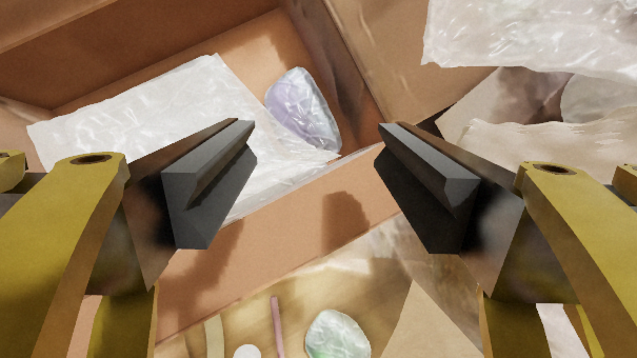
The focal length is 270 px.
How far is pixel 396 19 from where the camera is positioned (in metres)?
0.202

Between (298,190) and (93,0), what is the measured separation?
209 millimetres

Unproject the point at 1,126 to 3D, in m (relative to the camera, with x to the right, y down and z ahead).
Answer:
(-0.255, -0.041, 0.215)

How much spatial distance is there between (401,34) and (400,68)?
0.023m

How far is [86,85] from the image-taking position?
274 mm

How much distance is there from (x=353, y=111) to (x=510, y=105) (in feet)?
0.457

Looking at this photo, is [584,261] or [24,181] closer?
[584,261]

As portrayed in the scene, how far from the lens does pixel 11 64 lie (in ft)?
0.680

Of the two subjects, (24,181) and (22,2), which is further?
(22,2)

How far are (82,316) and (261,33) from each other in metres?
0.306

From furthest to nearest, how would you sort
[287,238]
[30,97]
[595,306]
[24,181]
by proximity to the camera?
[30,97], [287,238], [24,181], [595,306]

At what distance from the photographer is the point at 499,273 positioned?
0.053m

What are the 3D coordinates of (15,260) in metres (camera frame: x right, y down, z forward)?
(-0.026, 0.007, 0.022)

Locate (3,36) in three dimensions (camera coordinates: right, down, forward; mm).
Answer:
(-232, -104, 200)

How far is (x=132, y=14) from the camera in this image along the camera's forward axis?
0.727ft

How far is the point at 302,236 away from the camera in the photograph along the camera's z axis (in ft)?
0.534

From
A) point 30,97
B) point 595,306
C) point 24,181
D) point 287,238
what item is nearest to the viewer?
point 595,306

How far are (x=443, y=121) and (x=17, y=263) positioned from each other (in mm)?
215

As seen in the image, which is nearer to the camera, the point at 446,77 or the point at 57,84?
the point at 446,77

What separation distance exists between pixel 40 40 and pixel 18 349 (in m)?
0.287

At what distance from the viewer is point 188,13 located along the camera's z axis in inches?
9.94

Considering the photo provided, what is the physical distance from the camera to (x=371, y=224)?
14.7cm

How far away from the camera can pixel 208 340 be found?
1.003ft
